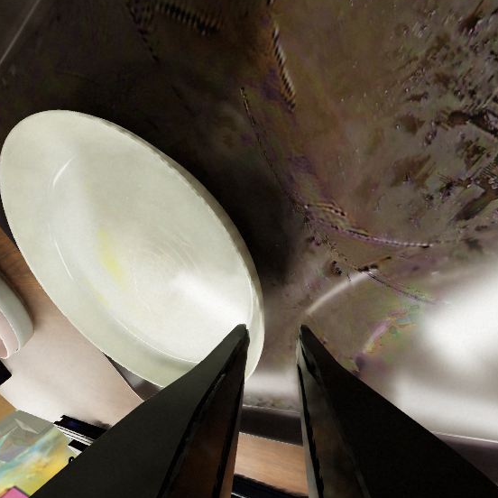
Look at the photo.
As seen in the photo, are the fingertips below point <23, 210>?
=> yes
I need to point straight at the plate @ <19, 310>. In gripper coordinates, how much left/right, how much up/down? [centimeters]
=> 29.1 centimeters left, 7.8 centimeters down
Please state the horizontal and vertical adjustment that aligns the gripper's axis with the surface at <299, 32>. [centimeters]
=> 1.0 centimeters right, 10.8 centimeters up
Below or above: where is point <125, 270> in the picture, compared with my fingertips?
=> above
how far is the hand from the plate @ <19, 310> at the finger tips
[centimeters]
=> 32.3 centimeters
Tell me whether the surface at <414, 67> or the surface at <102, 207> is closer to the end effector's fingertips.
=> the surface at <414, 67>
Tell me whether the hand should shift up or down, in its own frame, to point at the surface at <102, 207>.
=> up
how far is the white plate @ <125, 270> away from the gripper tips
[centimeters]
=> 12.4 centimeters
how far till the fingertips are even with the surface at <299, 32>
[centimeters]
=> 2.9 centimeters
